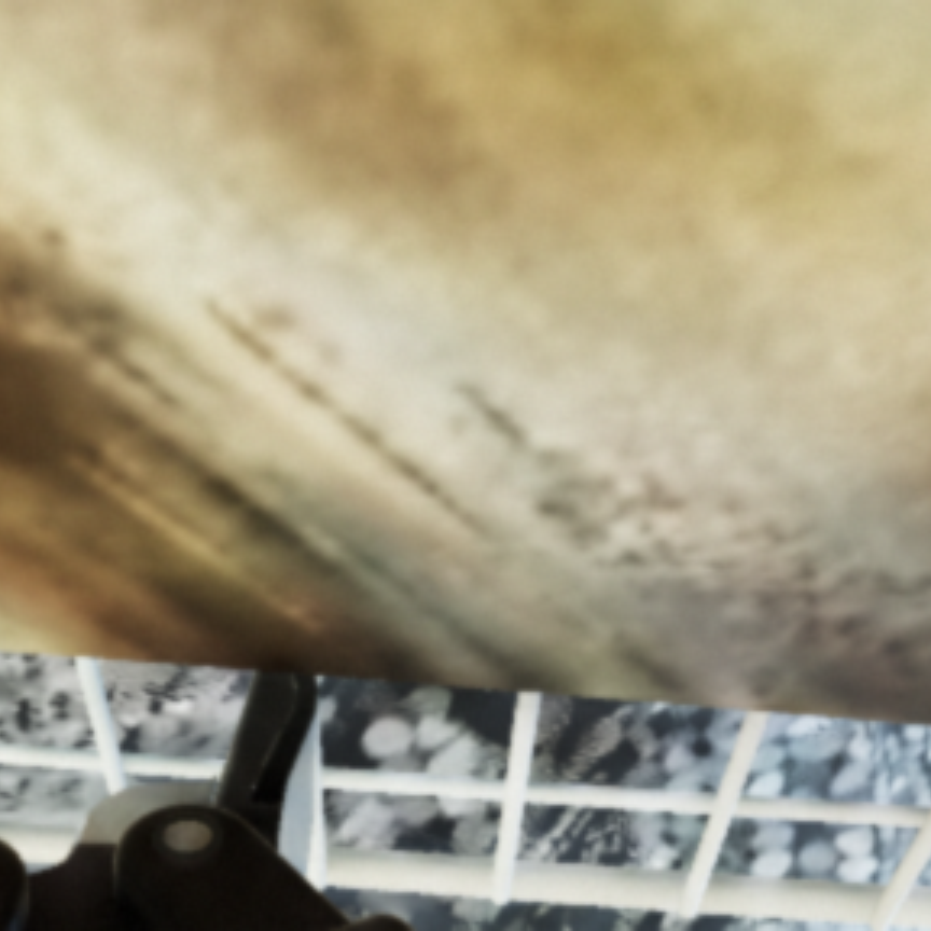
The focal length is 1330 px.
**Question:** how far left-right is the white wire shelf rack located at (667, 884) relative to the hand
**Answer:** 0.8 cm to the right

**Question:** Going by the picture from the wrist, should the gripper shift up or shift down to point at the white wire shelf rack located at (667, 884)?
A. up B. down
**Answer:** B.

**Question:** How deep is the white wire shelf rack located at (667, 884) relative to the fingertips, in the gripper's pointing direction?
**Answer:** 1.8 cm

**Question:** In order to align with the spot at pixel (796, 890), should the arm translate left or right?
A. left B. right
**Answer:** B.

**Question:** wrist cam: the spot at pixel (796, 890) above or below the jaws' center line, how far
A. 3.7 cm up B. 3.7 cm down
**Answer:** B.

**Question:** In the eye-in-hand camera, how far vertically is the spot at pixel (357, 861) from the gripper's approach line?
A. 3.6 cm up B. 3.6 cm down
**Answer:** B.

